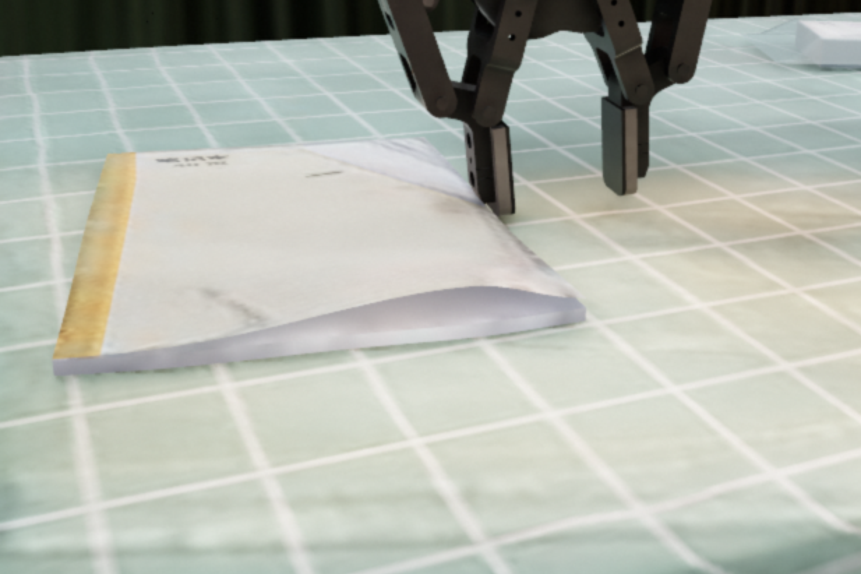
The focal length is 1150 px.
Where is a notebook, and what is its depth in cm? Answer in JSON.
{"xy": [370, 263], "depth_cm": 38.5}
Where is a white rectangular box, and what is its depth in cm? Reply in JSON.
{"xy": [787, 41], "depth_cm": 78.6}
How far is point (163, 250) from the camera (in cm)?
40.1
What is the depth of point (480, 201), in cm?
46.1
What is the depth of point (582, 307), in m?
0.367
